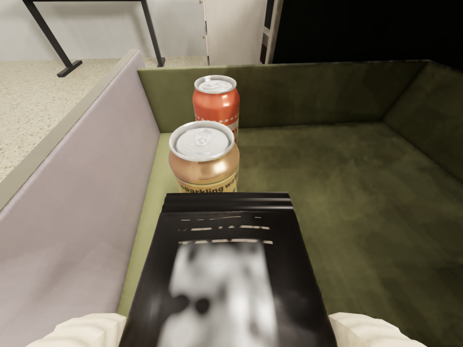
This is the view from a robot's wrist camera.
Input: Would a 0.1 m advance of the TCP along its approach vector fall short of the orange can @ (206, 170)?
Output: no
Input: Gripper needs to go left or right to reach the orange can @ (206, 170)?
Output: left
